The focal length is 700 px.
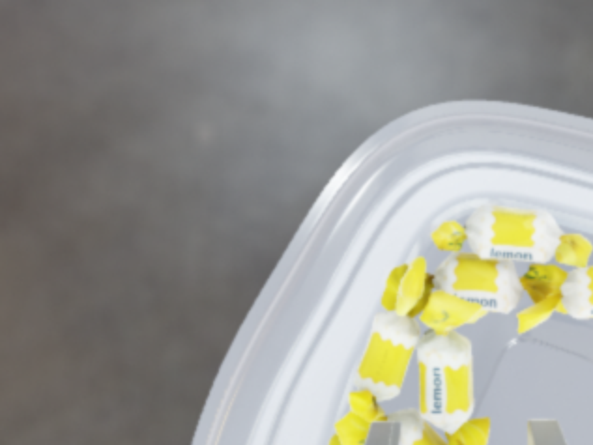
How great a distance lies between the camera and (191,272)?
23.6 cm

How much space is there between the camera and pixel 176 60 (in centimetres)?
23.3

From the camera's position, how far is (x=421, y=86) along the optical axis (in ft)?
0.687

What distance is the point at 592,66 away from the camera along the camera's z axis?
0.632 feet

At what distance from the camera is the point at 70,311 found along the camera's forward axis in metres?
0.250

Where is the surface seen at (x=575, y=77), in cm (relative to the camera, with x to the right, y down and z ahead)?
(8.5, -4.4, 19.5)

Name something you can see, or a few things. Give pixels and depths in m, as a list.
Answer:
- sweet (449,402): 0.200 m
- candy (489,219): 0.192 m

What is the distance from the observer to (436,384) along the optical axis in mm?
201

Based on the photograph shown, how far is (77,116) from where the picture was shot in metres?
0.244

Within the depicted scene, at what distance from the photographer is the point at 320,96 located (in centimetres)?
21.9
